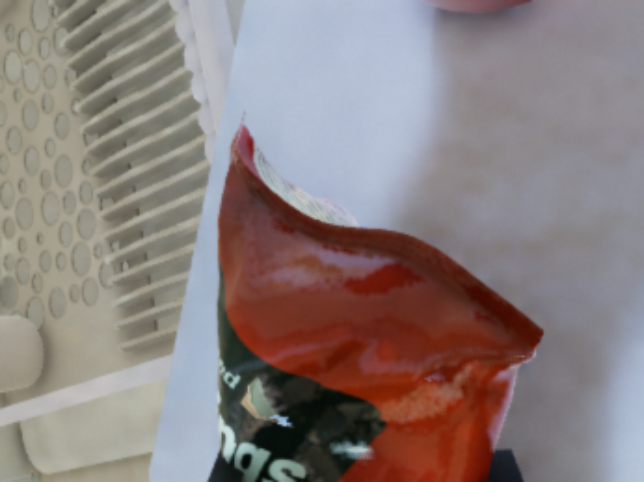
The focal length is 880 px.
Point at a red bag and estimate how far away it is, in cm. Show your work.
Position in the image: (339, 443)
Edge pixels: (218, 362), (503, 422)
Span in the image = sqrt((503 - 218)^2 + (422 - 362)^2) = 291 px
Actual span: about 5.8 cm
Depth = focal length * actual span / span in the image = 880 * 5.8 / 291 = 17.5 cm
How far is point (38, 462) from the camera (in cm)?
74.8
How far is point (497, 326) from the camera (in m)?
0.145
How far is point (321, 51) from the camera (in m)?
0.275
